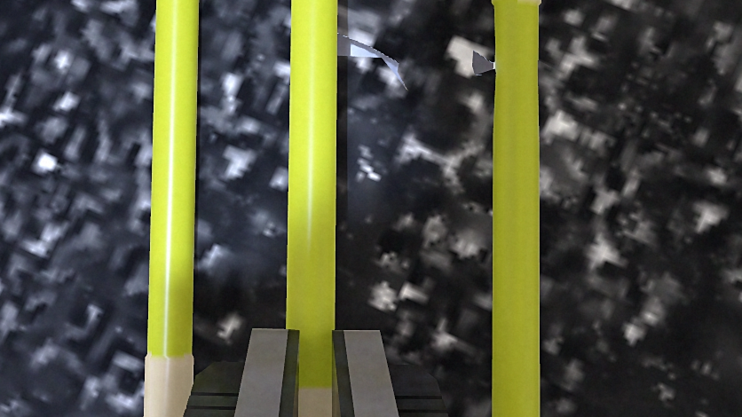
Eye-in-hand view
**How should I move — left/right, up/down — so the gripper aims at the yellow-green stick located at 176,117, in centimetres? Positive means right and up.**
[-2.2, 3.6]

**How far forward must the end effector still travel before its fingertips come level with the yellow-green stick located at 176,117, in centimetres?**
2.9

